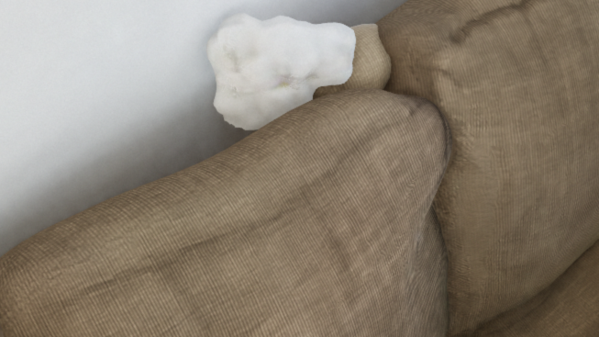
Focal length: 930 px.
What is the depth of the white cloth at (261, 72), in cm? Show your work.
Actual span: about 15.4 cm
Opposite edges: (213, 69), (348, 78)
Span in pixels = sqrt((348 - 213)^2 + (78 - 69)^2) = 135 px
Distance = focal length * actual span / span in pixels = 930 * 15.4 / 135 = 106.1 cm
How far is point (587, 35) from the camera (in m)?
1.140
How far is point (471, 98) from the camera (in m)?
1.080
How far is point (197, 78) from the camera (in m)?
1.115
